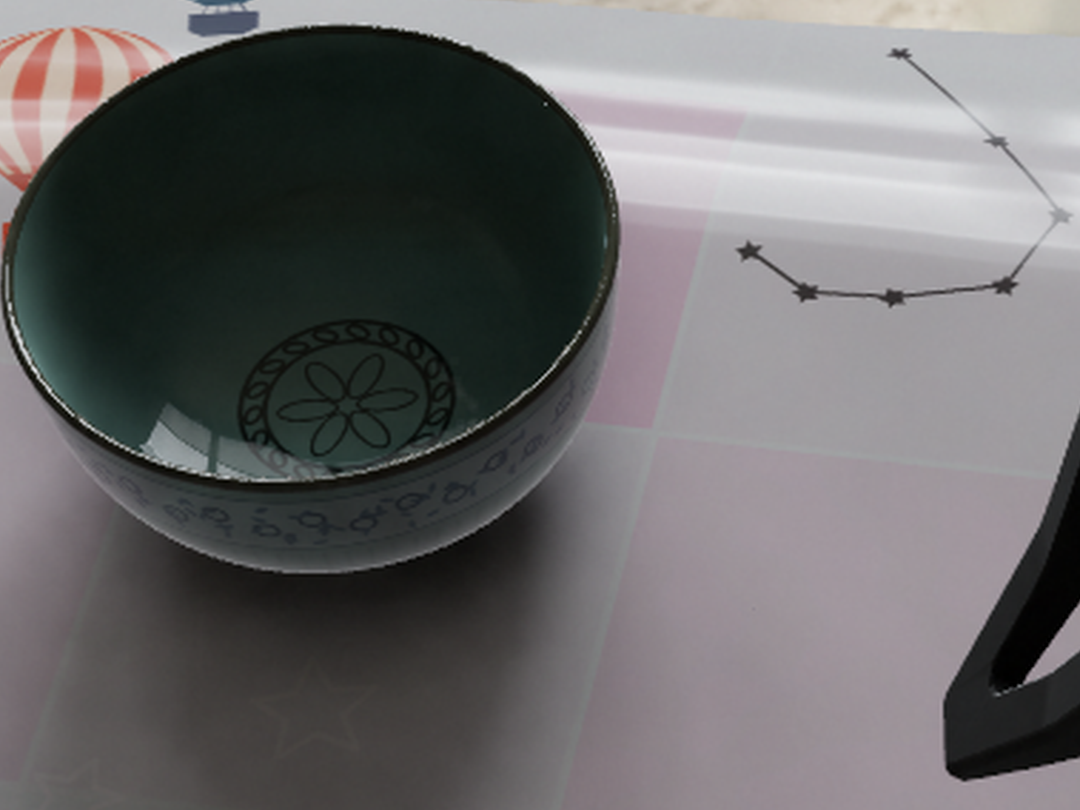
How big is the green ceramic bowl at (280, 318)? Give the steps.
Physical span ~ 11.1 cm
Edges: (0, 298), (618, 298)
Apparent span = 618 - 0 = 618 px
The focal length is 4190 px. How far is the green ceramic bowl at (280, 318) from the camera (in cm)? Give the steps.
Distance from the camera = focal length * physical span / apparent span = 4190 * 11.1 / 618 = 75.3 cm
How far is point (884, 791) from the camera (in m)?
0.747
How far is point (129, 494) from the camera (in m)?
0.740
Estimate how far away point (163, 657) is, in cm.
76.7
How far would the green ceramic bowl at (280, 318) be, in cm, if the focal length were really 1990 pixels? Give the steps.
Distance from the camera = focal length * physical span / apparent span = 1990 * 11.1 / 618 = 35.7 cm
